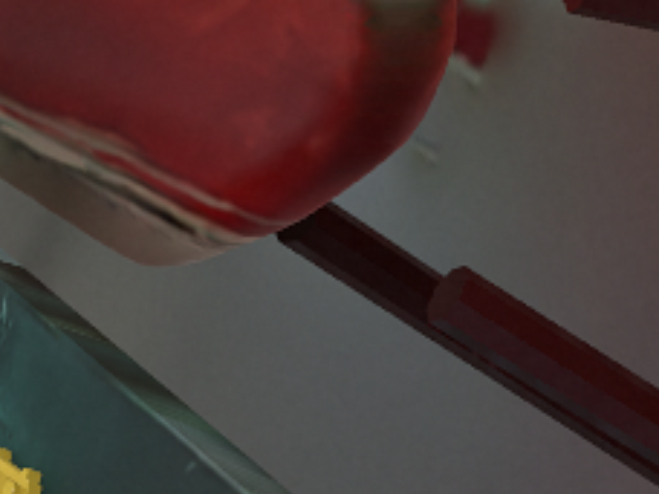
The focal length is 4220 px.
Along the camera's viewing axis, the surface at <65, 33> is 5.9 ft out.
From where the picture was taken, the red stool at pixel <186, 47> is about 5.8 ft away.
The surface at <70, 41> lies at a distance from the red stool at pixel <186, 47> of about 0.2 ft.
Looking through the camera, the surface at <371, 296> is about 6.2 ft away.
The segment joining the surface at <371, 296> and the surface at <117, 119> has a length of 0.6 ft.
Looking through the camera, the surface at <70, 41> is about 5.9 ft away.
